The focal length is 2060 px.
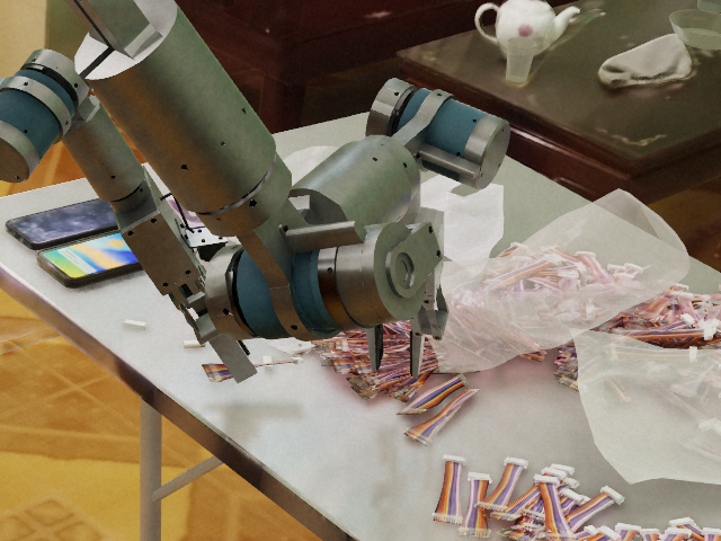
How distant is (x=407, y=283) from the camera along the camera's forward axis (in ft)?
4.432

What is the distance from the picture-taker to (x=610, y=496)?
1.873m

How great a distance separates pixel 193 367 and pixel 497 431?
302mm

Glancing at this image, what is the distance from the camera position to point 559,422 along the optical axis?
199.7 cm

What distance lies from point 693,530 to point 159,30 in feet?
2.700

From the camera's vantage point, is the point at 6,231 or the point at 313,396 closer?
the point at 313,396

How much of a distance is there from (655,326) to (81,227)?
62.3 centimetres

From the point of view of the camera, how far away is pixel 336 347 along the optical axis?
203.8 centimetres

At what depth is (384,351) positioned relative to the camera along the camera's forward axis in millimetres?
2039

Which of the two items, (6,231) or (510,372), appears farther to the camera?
(6,231)

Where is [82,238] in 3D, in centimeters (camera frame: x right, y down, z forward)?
(-29.9, -3.5, 221.9)

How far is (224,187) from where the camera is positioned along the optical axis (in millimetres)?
1281

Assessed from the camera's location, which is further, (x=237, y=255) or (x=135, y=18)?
(x=237, y=255)

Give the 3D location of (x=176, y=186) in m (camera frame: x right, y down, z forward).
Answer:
(-0.115, -0.052, 1.287)

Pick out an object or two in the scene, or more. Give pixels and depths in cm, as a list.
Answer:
- clear plastic bag [677,390]: 194.2 cm
- multicoloured wire strip [451,500]: 184.7 cm
- phone [65,268]: 213.9 cm
- capped wire strip [516,467]: 190.4 cm

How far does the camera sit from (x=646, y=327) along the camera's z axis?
2123mm

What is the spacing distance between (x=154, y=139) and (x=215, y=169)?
4.3 cm

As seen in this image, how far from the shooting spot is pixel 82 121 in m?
1.742
